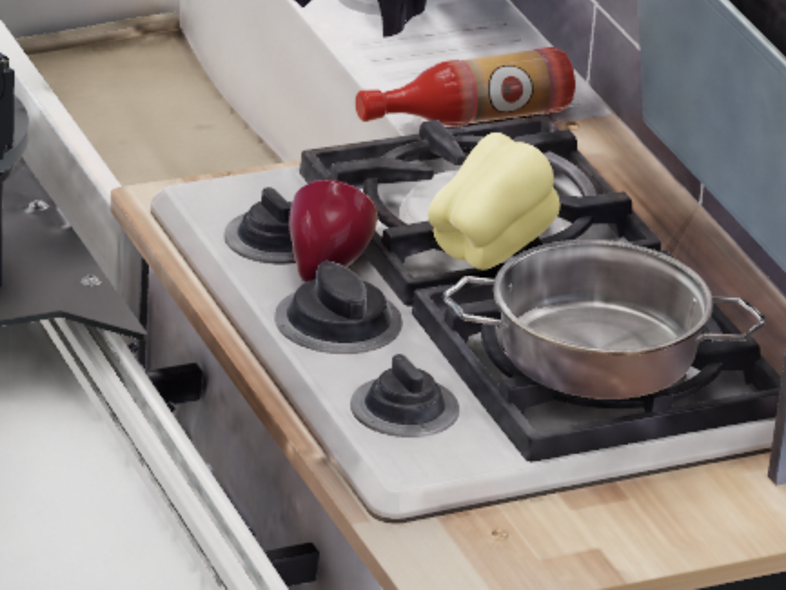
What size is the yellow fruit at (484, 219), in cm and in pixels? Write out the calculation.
Real span ≈ 6.5 cm
Edges: (454, 257), (540, 151)
Span in pixels = sqrt((540 - 454)^2 + (257 - 151)^2) = 136 px
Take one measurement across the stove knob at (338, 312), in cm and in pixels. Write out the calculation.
Real span ≈ 3.5 cm
Edges: (321, 340), (361, 279)
Span in pixels = sqrt((361 - 321)^2 + (340 - 279)^2) = 73 px
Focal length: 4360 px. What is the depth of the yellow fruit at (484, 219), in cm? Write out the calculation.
Depth = focal length * real span / span in pixels = 4360 * 6.5 / 136 = 208.4 cm
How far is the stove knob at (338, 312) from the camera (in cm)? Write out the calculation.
Depth = focal length * real span / span in pixels = 4360 * 3.5 / 73 = 209.0 cm
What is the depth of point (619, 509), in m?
1.927
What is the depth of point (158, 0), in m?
2.481
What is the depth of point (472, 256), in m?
2.037
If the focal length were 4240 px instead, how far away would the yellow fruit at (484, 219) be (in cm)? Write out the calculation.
Depth = focal length * real span / span in pixels = 4240 * 6.5 / 136 = 202.6 cm
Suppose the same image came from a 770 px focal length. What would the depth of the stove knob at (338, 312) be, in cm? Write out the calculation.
Depth = focal length * real span / span in pixels = 770 * 3.5 / 73 = 36.9 cm
